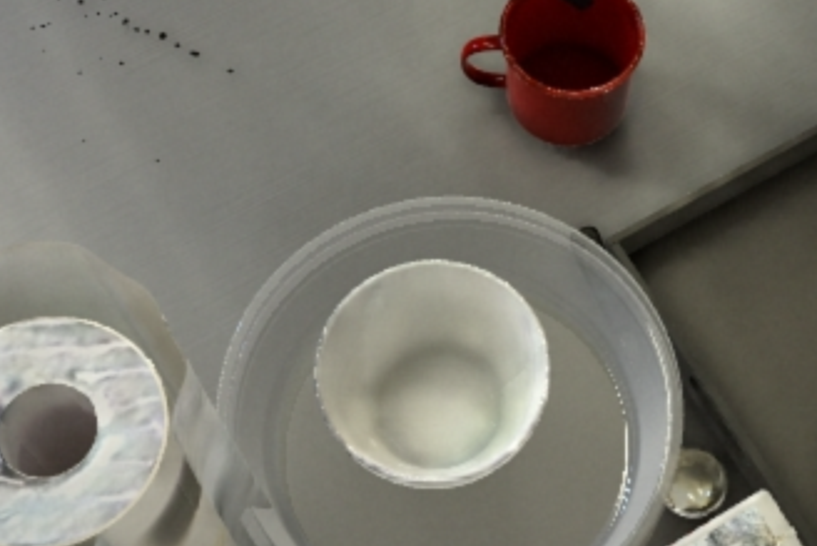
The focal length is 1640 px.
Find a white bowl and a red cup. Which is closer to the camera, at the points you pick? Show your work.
White bowl: pixel (442, 365), depth ≈ 98.3 cm
Red cup: pixel (586, 78), depth ≈ 109.7 cm
Compare the depths: 98.3 < 109.7
Closer to the camera: white bowl
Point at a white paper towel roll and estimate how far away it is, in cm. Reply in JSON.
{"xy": [61, 469], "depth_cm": 78.7}
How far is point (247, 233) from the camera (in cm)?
104.0
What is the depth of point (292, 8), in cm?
110.6
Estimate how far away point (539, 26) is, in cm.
107.6
